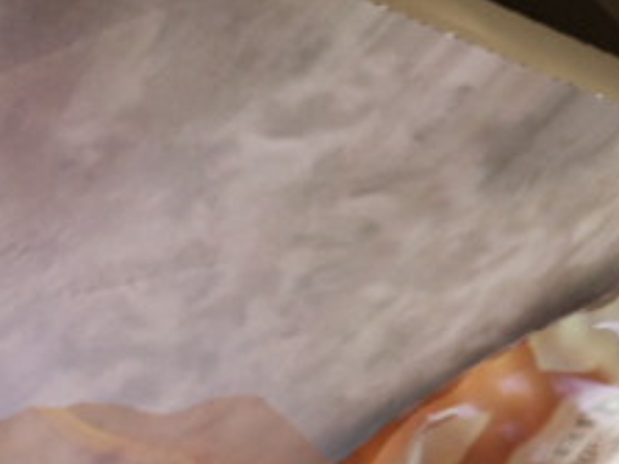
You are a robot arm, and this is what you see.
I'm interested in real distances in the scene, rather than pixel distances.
Question: Say how far the spot at pixel 417,423 is from the spot at pixel 48,390.
Answer: 10.2 cm

Question: Range to the spot at pixel 512,382?
Answer: 35.5 cm

Question: I'd like the distance from the camera to the spot at pixel 48,390.
Answer: 27.2 cm

Question: From the viewpoint of this shot, is the spot at pixel 534,457 under 53 cm away?
Answer: yes

Question: Does the spot at pixel 478,334 lie farther from the camera than the spot at pixel 267,282?
Answer: yes

